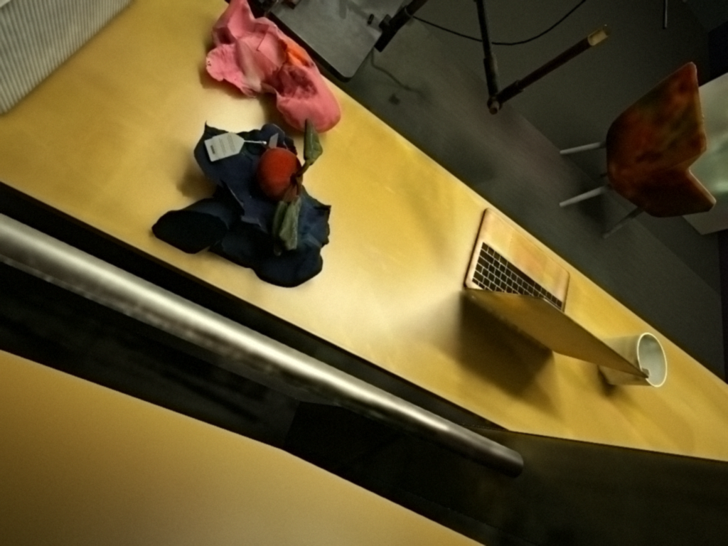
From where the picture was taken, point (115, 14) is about 23 inches away.
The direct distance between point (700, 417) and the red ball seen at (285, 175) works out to 55 inches.
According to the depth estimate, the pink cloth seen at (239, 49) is 25 inches from the camera.
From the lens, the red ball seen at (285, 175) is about 23 inches away.
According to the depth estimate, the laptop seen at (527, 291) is 36 inches from the camera.
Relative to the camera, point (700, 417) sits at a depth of 47 inches.
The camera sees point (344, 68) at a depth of 31 inches.
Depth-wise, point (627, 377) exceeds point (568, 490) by 18 inches.
